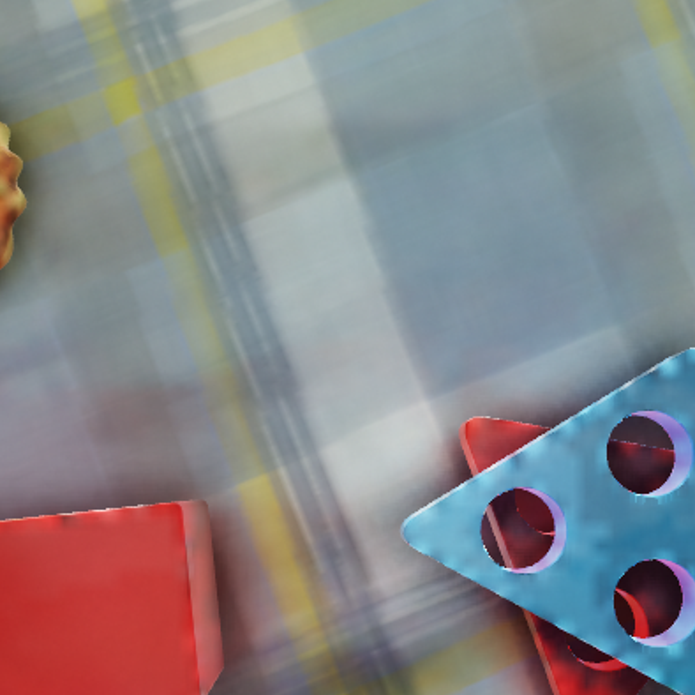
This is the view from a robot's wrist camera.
Q: Which is farther from the spot the photo was taken from, the spot at (563, 145) or the blue triangle block at (582, 477)?
A: The spot at (563, 145).
Q: Depth-wise, the spot at (385, 528) or the spot at (149, 621): which comes first?
A: The spot at (149, 621).
Q: Estimate the camera's range to the spot at (267, 634).
A: 15.3 cm.
Q: Answer this for the image: the spot at (9, 674) closer to the camera than the spot at (604, 170)?
A: Yes.
Q: So how far away from us is the spot at (424, 127) in this picture?
A: 16.6 cm.
Q: The blue triangle block at (582, 477) is how far from the spot at (563, 145)?
A: 5.7 cm.
